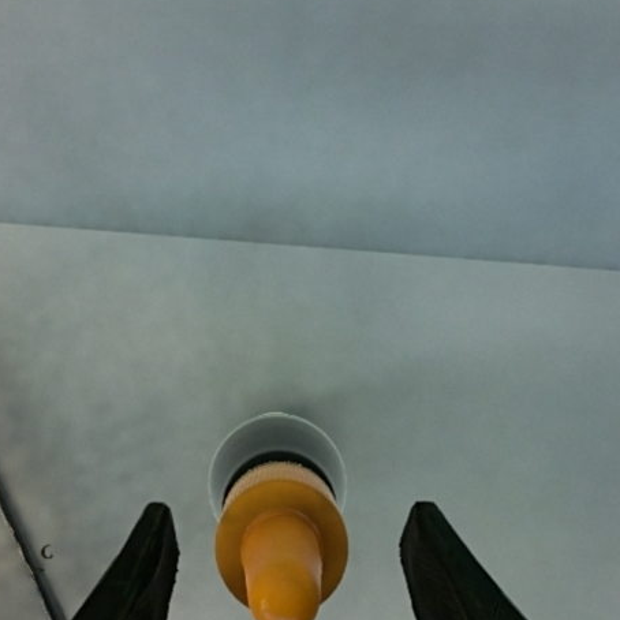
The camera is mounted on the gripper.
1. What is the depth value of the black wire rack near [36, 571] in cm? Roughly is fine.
19 centimetres
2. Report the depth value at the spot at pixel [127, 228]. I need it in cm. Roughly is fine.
25 centimetres
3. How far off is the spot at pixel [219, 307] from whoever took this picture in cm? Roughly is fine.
25 centimetres
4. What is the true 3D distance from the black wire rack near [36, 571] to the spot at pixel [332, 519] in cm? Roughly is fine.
23 centimetres
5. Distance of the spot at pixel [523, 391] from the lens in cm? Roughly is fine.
25 centimetres
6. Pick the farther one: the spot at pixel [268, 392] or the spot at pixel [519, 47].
the spot at pixel [268, 392]
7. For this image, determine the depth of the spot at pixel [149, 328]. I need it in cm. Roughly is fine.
24 centimetres
